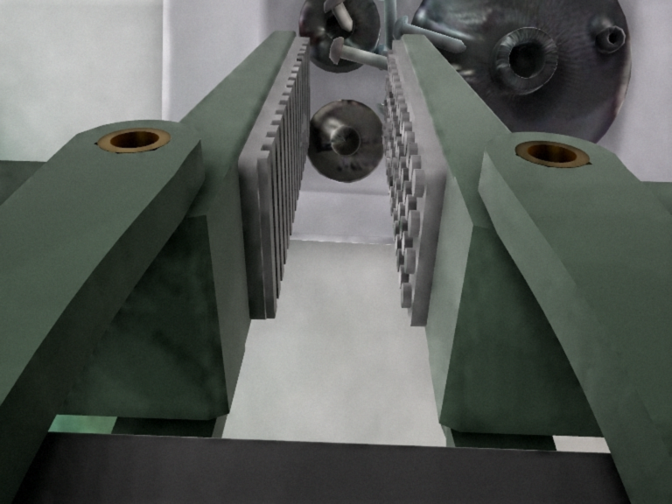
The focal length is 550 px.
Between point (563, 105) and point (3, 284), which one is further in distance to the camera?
point (563, 105)

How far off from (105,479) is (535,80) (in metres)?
0.118

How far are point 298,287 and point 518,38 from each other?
7.6 cm

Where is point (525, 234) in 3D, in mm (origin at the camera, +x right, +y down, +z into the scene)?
(13, -1, 38)

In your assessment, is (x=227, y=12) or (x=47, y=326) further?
(x=227, y=12)

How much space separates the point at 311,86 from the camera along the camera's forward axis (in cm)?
13.0

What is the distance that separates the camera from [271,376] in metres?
0.143

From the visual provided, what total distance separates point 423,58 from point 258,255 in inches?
2.06

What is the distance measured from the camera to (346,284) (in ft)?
0.457

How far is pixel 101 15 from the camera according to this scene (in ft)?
0.427

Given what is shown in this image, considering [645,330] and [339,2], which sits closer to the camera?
[645,330]

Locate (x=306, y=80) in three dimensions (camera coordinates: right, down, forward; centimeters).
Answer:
(-0.6, -3.4, 11.0)

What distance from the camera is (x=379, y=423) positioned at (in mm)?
144

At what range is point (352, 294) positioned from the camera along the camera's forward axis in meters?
0.140

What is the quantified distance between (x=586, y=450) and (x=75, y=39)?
164mm

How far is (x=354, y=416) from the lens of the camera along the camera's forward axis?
14.4 cm

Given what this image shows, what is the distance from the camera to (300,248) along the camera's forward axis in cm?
13.8
